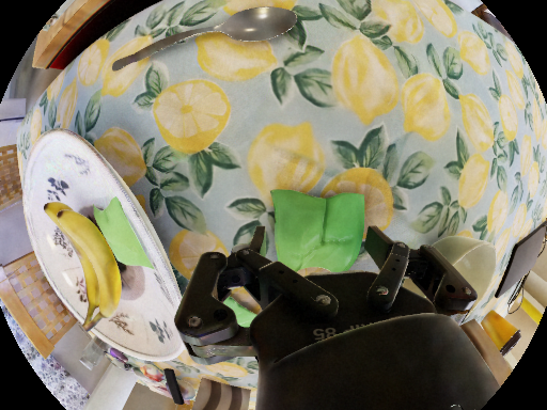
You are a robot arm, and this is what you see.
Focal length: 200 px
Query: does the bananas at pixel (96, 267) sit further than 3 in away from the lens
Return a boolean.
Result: true
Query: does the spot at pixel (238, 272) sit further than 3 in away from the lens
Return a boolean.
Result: true
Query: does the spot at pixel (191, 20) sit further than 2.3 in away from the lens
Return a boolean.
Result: true
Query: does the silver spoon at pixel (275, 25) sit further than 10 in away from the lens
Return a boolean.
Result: false
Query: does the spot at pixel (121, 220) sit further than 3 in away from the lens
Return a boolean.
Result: true
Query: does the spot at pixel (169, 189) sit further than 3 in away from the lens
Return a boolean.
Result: true
